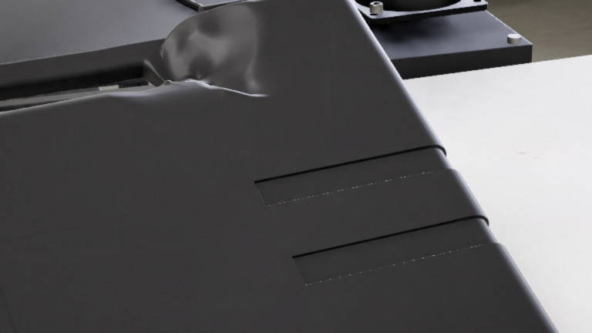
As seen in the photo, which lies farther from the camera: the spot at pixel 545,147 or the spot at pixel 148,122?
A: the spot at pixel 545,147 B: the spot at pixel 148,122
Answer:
A
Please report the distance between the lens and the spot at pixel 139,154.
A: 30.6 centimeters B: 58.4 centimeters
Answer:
B
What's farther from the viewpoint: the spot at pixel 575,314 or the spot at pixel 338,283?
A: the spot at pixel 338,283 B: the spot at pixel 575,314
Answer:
B
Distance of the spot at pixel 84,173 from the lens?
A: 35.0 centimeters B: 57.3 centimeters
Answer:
B
